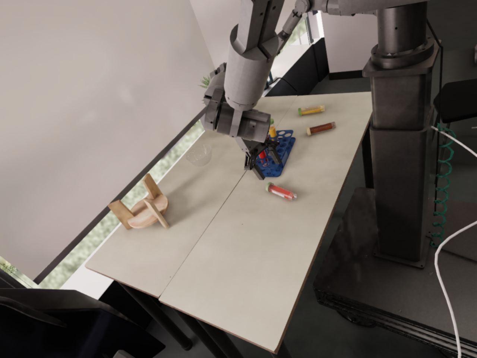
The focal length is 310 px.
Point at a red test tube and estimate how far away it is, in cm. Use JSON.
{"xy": [279, 192], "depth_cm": 108.6}
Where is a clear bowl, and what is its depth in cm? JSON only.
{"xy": [196, 154], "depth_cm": 146.3}
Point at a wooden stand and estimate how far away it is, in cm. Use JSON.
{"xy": [152, 207], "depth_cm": 109.7}
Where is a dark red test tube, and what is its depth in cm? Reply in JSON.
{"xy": [316, 128], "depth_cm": 130.5}
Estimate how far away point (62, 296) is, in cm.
107.8
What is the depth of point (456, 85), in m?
1.840
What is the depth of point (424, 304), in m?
1.033
